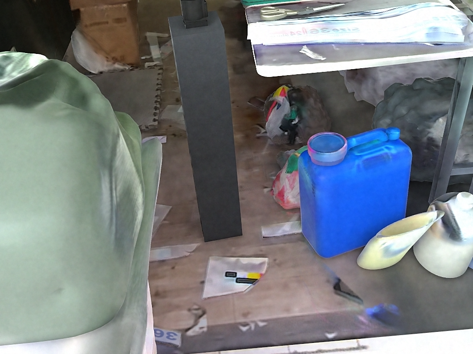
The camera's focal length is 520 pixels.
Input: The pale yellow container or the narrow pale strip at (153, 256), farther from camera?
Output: The narrow pale strip is more distant.
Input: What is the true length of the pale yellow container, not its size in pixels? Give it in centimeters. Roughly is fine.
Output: Roughly 26 cm.
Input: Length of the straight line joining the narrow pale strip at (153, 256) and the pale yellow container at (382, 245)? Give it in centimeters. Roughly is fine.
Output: About 78 cm, straight-line.
